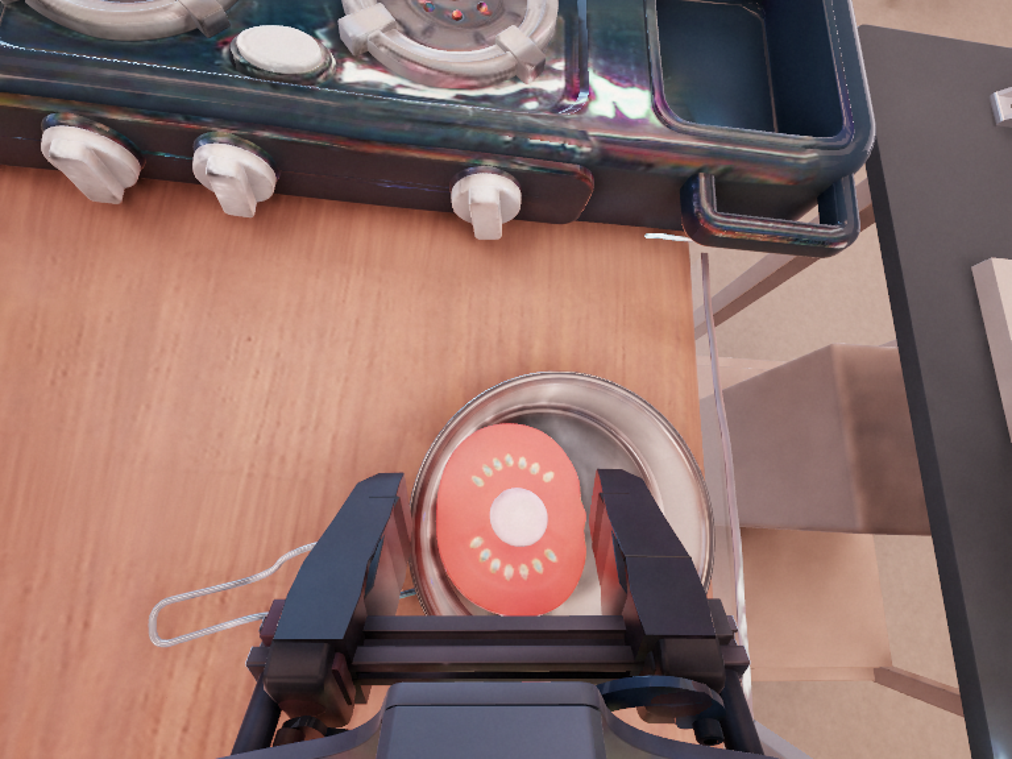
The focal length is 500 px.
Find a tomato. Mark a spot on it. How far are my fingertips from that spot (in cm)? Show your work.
Where the fingertips would meet: at (501, 493), depth: about 13.8 cm
Tomato: at (534, 539), depth: about 15.0 cm
Ahead = object depth - fingertip depth = 15.0 - 13.8 = 1.2 cm
Right of the fingertips: about 1.0 cm
Down from the fingertips: about 1.7 cm
Total distance = sqrt(ahead^2 + right^2 + down^2) = sqrt(1.2^2 + 1.0^2 + 1.7^2) = 2.3 cm
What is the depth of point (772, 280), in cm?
51.2
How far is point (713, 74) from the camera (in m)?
0.23
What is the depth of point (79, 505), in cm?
16.7
